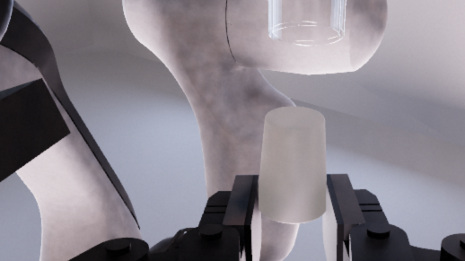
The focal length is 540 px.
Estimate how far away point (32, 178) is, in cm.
39.5
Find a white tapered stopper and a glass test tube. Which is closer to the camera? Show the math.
White tapered stopper: at (291, 183), depth ≈ 14.1 cm
Glass test tube: at (292, 7), depth ≈ 12.1 cm
Comparison: 12.1 < 14.1
Closer to the camera: glass test tube
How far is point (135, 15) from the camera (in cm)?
50.8
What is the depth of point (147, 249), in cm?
11.1
